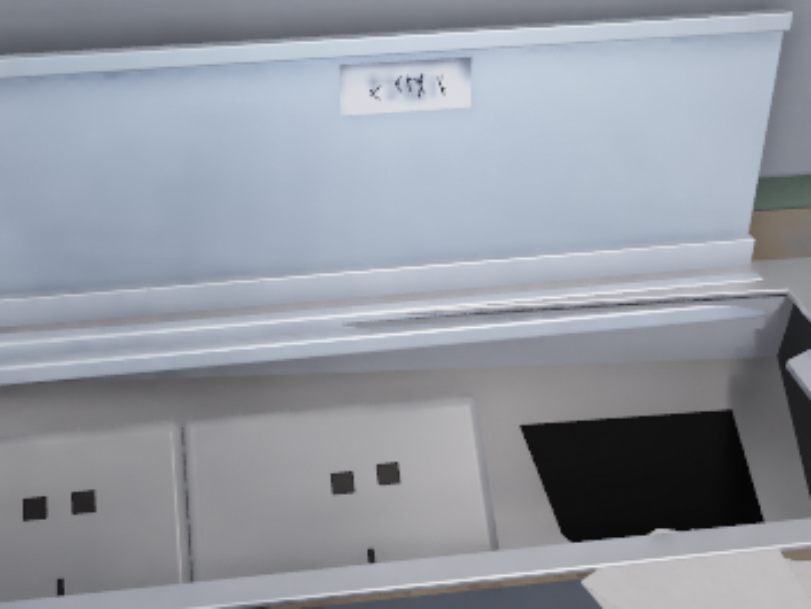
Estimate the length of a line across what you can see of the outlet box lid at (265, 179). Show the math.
Real size ≈ 8.8 cm
Edges: (257, 39), (276, 360)
Apparent size = √((276 - 257)² + (360 - 39)²) = 322 px
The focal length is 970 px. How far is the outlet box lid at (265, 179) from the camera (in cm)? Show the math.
Depth = focal length × real size / apparent size = 970 × 8.8 / 322 = 26.5 cm
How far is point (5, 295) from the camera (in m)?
0.273
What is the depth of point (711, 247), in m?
0.290
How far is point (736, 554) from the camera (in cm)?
20.5
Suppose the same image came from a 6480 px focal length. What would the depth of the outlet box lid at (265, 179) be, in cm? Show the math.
Depth = focal length × real size / apparent size = 6480 × 8.8 / 322 = 177.1 cm
